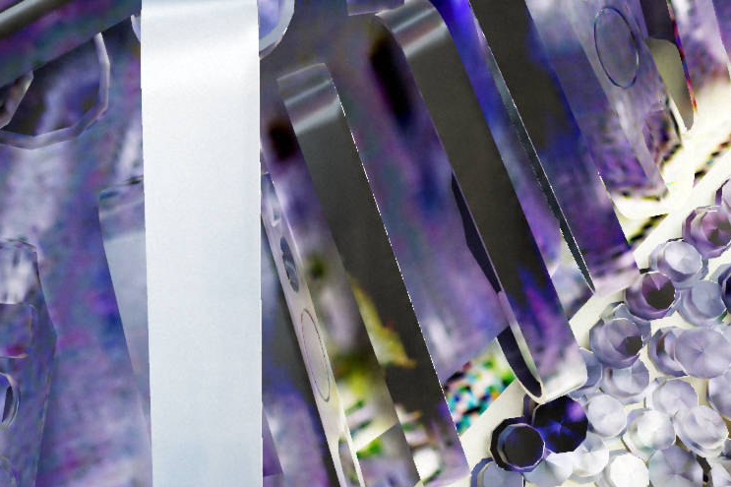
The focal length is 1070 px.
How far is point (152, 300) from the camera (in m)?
0.094
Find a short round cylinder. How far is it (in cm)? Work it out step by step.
Pixel: (679, 259)
Edge pixels: (658, 244), (698, 280)
Apparent span = sqrt((698 - 658)^2 + (280 - 244)^2) = 54 px
Physical span: about 1.2 cm
Depth = focal length * physical span / apparent span = 1070 * 1.2 / 54 = 23.8 cm
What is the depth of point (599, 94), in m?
0.234
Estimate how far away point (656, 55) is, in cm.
25.5
